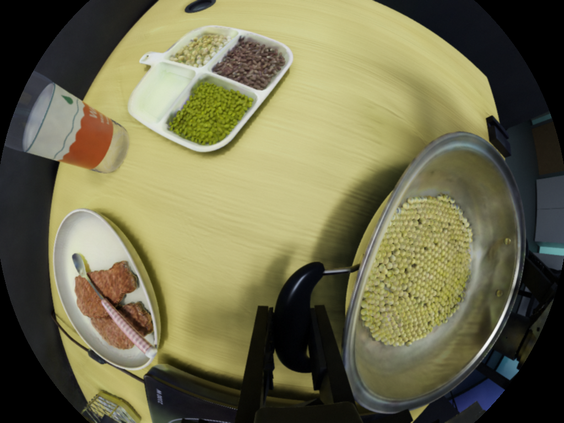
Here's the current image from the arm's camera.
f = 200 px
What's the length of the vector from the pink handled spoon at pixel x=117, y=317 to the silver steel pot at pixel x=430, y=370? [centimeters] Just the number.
37.1

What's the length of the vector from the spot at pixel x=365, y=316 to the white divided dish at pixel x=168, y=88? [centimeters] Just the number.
34.0

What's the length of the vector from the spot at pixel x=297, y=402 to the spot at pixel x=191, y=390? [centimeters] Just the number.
12.6

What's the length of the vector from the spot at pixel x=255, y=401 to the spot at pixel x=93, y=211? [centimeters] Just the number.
22.6

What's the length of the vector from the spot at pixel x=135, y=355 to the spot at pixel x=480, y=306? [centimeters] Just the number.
47.4

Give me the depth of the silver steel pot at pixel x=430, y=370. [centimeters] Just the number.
13.4

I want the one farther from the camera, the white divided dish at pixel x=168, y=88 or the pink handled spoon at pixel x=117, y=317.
white divided dish

